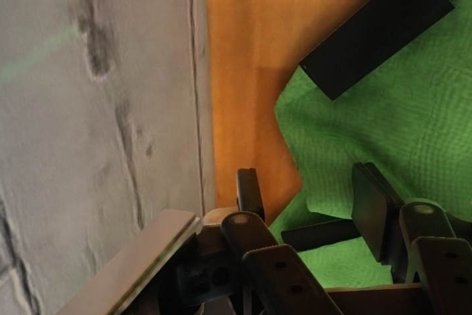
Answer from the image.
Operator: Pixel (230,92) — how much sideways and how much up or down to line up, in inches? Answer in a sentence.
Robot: To line the gripper up with pixel (230,92), it should move 1.0 inches left and 1.0 inches up.
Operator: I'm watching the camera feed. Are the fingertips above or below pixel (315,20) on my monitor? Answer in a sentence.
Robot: In the frame, the fingertips are below pixel (315,20).
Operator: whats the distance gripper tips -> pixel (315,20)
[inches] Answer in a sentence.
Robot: The Euclidean distance from the gripper fingertips to pixel (315,20) is 2.4 inches.
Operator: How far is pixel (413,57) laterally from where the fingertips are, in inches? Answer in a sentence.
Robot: Taken left-right from the claw, pixel (413,57) is located 1.5 inches right.
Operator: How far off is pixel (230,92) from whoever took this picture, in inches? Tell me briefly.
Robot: Measured from the camera, pixel (230,92) is 7.6 inches away.
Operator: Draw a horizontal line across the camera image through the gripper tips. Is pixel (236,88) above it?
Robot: Yes.
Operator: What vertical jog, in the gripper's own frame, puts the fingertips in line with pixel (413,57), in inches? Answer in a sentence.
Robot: The end-effector-frame vertical offset from the gripper line to pixel (413,57) comes out to 1.8 inches up.
